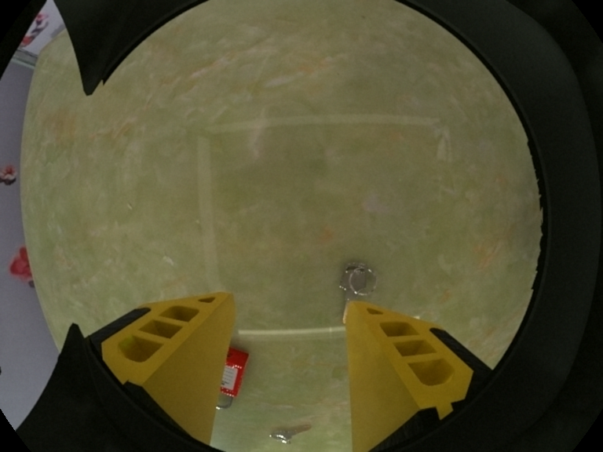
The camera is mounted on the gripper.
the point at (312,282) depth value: 18.2 cm
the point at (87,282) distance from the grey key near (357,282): 28.6 cm
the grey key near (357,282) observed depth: 17.8 cm
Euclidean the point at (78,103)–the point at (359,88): 29.9 cm
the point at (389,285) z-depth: 18.0 cm
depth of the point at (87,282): 19.4 cm
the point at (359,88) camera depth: 16.0 cm
